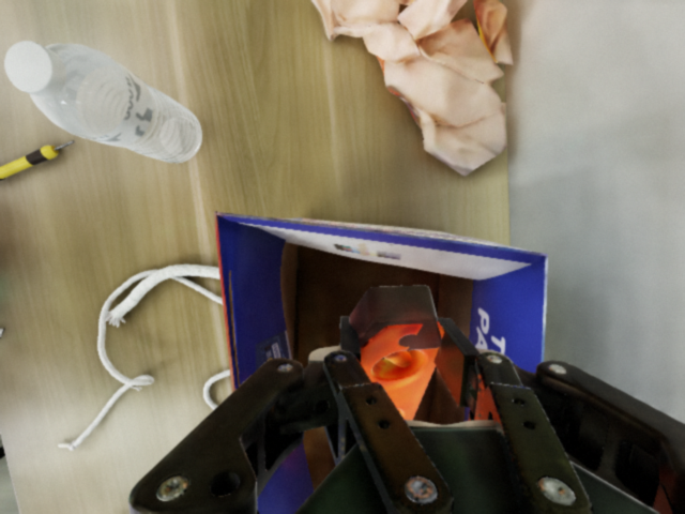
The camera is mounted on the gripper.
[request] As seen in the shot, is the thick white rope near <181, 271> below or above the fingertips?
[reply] above
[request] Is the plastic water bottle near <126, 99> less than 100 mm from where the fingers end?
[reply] no
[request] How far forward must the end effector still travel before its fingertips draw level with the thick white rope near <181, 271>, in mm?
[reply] 228
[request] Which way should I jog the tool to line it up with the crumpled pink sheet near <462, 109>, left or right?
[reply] right
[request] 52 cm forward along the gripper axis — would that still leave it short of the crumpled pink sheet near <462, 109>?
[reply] no
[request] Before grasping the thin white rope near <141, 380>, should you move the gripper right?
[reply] no
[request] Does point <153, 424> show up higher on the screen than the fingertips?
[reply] no
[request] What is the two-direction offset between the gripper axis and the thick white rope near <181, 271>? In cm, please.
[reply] 20 left, 3 down
